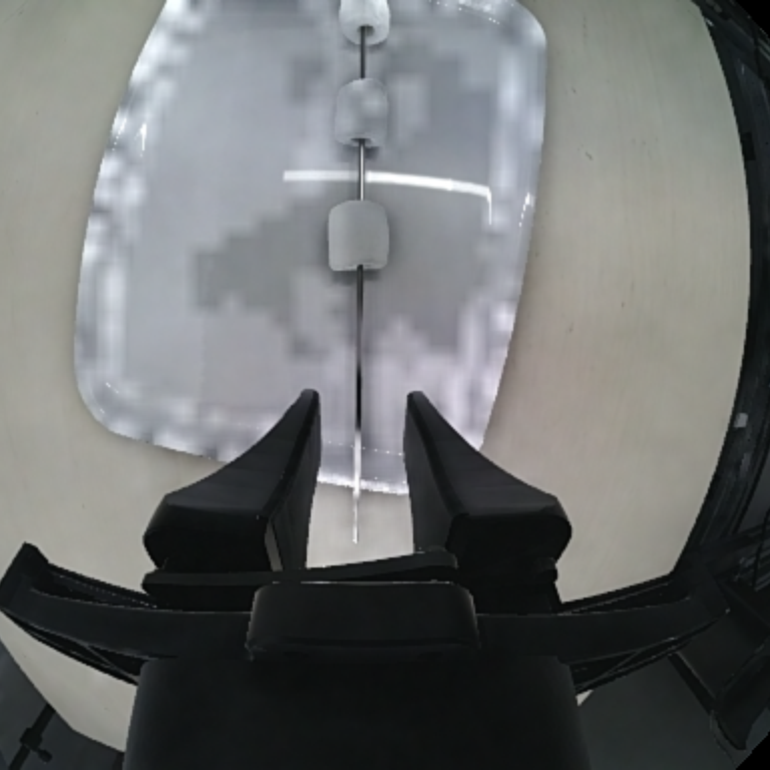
point 422,327 horizontal offset from tool tip: right by 2.4 centimeters
point 728,373 distance from fingertips: 25.6 centimeters
hand move to point 137,480: left by 12.0 centimeters, down by 6.0 centimeters, forward by 1.8 centimeters
TCP advance needed to reach point 422,327: 4.1 centimeters
Up/down to aim the jaws at point 422,327 (camera frame): up
